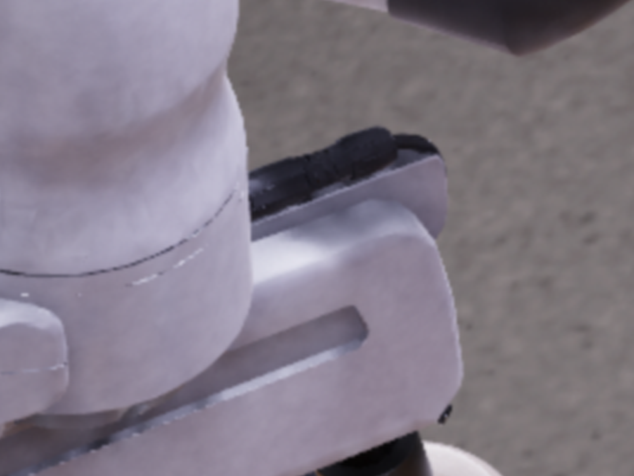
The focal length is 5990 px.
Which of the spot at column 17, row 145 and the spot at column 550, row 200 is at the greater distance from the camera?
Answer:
spot at column 550, row 200
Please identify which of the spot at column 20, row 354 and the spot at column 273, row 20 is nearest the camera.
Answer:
spot at column 20, row 354
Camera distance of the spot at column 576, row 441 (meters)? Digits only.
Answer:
3.11
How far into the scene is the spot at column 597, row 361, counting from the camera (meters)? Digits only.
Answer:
3.14
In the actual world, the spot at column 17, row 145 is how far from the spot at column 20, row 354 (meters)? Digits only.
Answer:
0.06
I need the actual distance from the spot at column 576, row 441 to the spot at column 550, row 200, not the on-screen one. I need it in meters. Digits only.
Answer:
0.18
